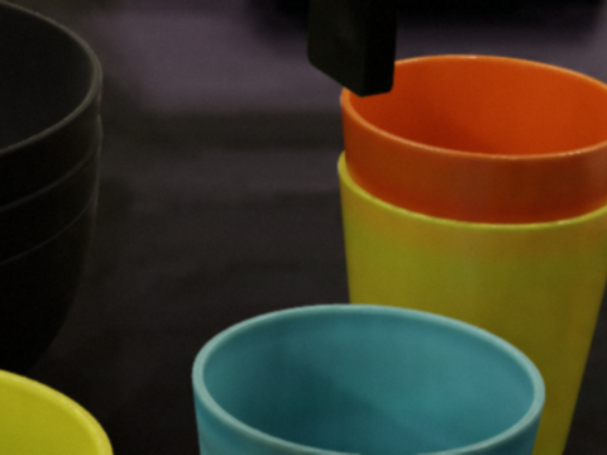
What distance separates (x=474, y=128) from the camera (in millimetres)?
719

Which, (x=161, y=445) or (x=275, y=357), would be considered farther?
(x=161, y=445)

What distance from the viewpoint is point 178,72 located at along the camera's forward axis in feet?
3.289

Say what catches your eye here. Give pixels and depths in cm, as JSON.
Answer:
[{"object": "orange cup", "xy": [549, 143], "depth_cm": 71.4}]

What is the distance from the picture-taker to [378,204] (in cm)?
66.4

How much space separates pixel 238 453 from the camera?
0.547m

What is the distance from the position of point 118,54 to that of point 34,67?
26.6cm

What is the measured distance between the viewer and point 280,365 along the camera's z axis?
60.1 centimetres

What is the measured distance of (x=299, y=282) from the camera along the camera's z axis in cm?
82.3

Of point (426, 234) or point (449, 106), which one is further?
point (449, 106)

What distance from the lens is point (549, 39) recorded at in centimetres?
106.1

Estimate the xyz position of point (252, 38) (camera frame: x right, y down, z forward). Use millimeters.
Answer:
(-21, -77, 1045)

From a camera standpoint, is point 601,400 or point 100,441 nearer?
point 100,441

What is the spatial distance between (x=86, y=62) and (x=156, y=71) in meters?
0.281

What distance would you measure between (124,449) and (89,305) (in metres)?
0.096

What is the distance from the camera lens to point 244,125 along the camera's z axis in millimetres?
952

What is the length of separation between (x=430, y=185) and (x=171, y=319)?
6.40 inches

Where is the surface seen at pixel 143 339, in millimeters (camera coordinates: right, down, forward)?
(-48, 34, 778)
